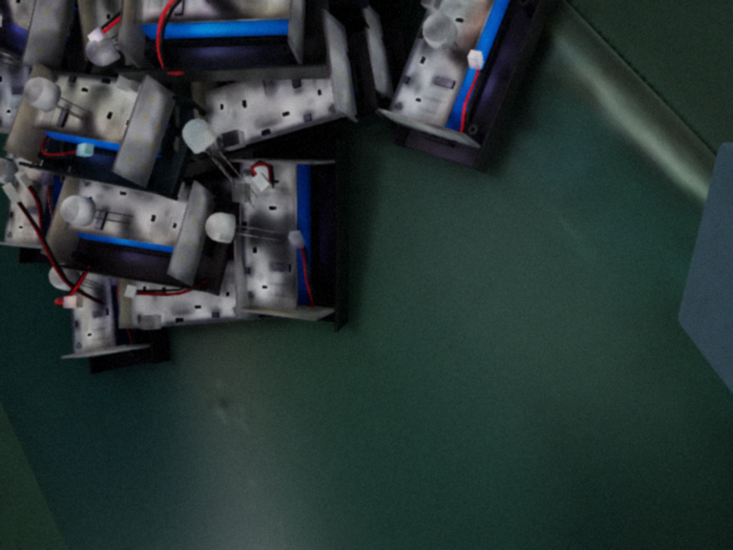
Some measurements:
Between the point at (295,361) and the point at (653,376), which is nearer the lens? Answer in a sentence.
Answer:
Between the point at (295,361) and the point at (653,376), the nearer to the camera turns out to be the point at (653,376).
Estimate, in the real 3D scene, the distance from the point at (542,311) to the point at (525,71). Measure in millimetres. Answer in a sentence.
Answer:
The distance separating the point at (542,311) and the point at (525,71) is roughly 105 mm.
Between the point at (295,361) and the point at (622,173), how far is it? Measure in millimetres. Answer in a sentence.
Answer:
Between the point at (622,173) and the point at (295,361), the distance is 176 mm.
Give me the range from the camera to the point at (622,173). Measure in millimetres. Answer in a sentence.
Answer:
Seen from the camera, the point at (622,173) lies at a depth of 301 mm.
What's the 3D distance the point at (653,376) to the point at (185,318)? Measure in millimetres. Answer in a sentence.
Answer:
The distance from the point at (653,376) to the point at (185,318) is 214 mm.
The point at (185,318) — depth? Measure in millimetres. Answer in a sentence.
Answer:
The point at (185,318) is at a depth of 351 mm.
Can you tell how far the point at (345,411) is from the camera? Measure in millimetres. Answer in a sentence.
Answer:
The point at (345,411) sits 344 mm from the camera.
